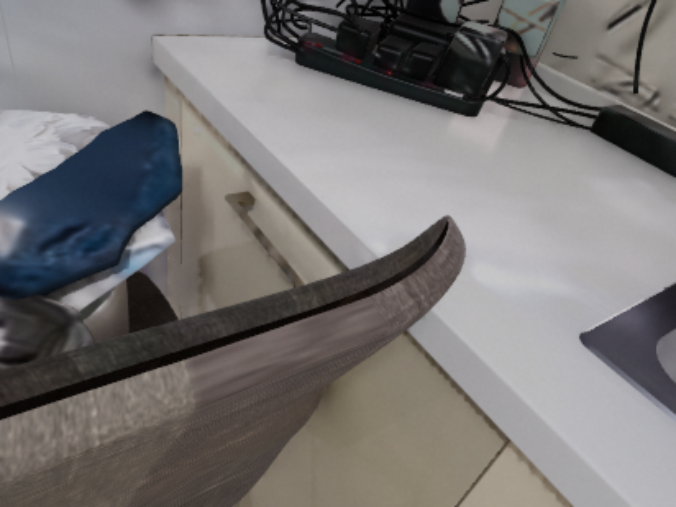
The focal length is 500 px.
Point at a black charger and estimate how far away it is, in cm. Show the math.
Pixel: (671, 143)
Edge pixels: (640, 159), (658, 123)
Size in pixels = √((658 - 640)² + (159 - 123)²) = 40 px
Actual size ≈ 5.6 cm
Depth = focal length × actual size / size in pixels = 500 × 5.6 / 40 = 70.0 cm
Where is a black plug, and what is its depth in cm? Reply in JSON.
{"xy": [396, 58], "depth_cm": 67.3}
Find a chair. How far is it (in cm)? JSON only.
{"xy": [176, 411], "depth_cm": 18.7}
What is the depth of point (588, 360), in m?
0.357
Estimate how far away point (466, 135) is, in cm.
63.3
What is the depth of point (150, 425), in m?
0.183
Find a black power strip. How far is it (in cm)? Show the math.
Pixel: (324, 53)
Edge pixels: (298, 46), (482, 107)
Size in pixels = √((482 - 298)² + (107 - 46)²) = 194 px
Actual size ≈ 26.3 cm
Depth = focal length × actual size / size in pixels = 500 × 26.3 / 194 = 67.8 cm
